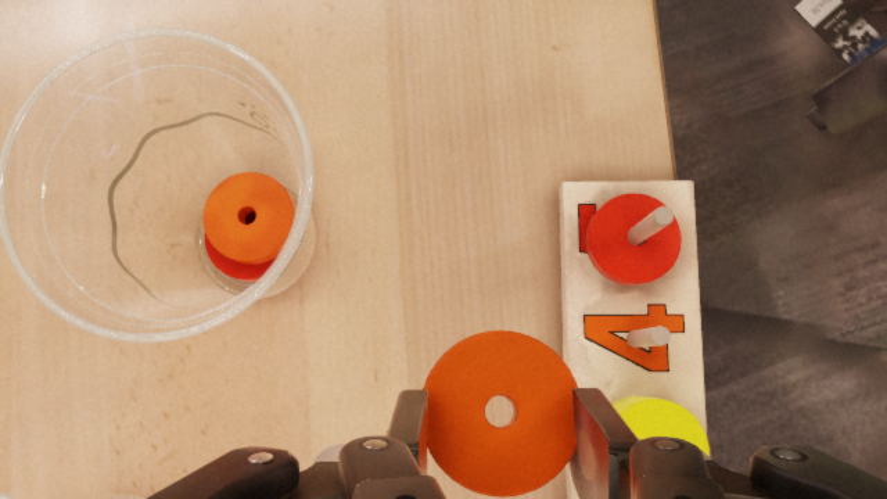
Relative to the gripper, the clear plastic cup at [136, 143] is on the left.
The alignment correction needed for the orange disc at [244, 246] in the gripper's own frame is 0.093 m left and 0.030 m up.
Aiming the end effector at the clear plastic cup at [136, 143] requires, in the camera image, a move up.
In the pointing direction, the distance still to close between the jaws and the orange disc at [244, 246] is 0.128 m.
